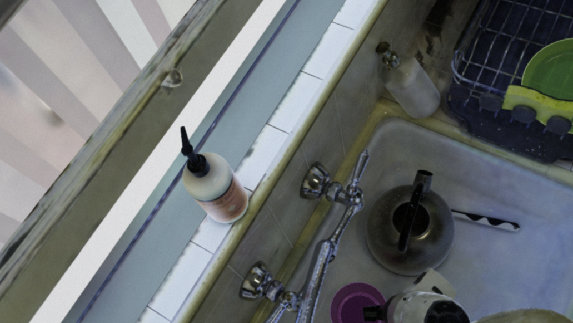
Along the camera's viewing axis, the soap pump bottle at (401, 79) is 996mm out.
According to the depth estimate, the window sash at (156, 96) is 577mm from the camera.
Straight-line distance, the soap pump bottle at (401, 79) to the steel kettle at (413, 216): 257mm.
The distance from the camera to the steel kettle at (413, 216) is 963mm.
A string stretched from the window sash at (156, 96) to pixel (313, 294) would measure 405mm.
